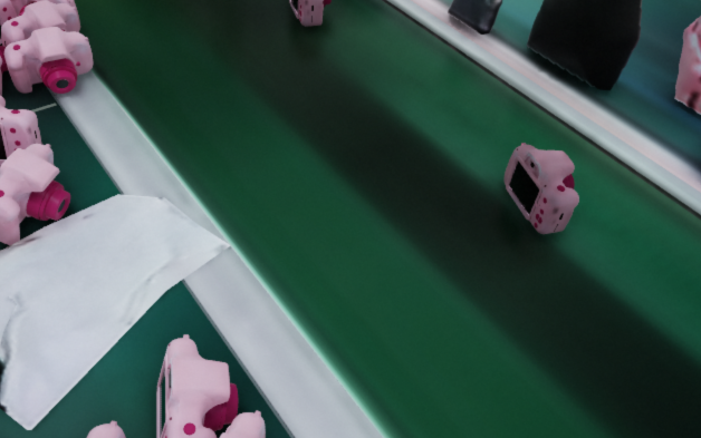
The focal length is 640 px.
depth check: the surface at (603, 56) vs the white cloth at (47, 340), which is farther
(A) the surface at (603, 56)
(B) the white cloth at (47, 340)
A
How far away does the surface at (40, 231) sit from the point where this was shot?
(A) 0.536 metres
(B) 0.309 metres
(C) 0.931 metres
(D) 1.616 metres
A
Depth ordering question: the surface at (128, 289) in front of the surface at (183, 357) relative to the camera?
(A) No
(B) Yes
A
